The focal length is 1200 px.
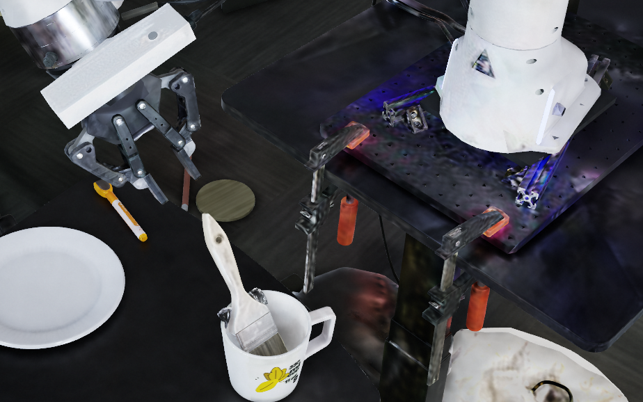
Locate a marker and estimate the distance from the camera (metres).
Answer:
[133,227], 1.465 metres

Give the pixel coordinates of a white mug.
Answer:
[248, 380]

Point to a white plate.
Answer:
[71,290]

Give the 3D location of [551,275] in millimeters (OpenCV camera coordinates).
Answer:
(259, 84, 1355)

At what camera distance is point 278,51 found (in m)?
2.950

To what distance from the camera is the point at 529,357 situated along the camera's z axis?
2179 millimetres

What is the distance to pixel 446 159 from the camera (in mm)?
1474

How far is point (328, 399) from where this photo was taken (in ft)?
4.270

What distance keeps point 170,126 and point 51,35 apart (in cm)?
15.2

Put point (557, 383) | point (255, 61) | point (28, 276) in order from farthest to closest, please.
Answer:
point (255, 61) > point (557, 383) > point (28, 276)

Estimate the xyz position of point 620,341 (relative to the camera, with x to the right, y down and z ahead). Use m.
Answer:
(0.576, 0.271, 2.317)

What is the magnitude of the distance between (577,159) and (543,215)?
11.8cm

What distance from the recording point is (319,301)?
2225 millimetres

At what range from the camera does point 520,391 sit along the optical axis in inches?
82.82

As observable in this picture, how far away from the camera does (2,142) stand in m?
2.647

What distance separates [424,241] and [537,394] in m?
0.829

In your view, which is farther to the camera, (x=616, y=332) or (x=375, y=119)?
(x=375, y=119)

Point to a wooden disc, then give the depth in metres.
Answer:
(225, 201), 2.532 metres

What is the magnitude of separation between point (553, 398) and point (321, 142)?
89.8 centimetres

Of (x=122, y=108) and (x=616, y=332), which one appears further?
(x=616, y=332)

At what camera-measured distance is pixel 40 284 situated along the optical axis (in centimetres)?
139.7

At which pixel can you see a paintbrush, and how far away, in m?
(259,321), 1.280 m
